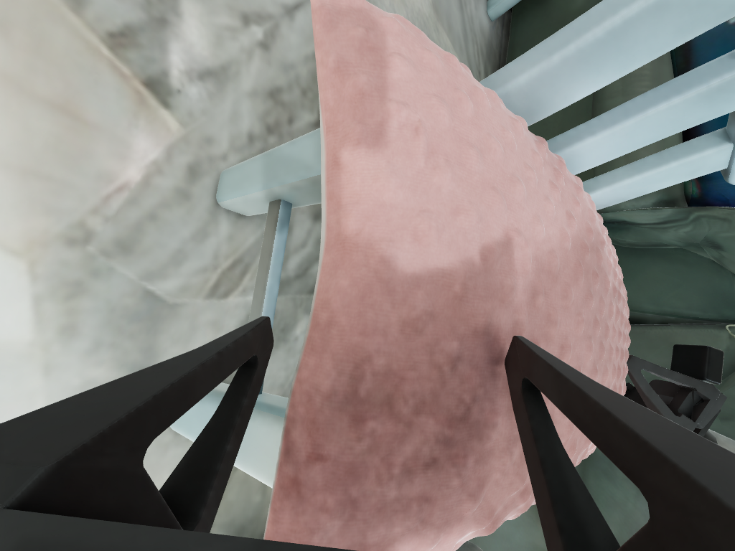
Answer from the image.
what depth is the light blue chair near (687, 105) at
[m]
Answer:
roughly 0.210 m
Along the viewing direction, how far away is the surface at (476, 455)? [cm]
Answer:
roughly 11.3 cm
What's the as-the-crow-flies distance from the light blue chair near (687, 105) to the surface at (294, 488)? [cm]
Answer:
roughly 32.2 cm
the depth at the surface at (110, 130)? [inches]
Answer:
roughly 12.9 in
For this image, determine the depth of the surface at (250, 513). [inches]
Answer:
roughly 16.4 in
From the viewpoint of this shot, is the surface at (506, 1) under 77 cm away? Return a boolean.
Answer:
false
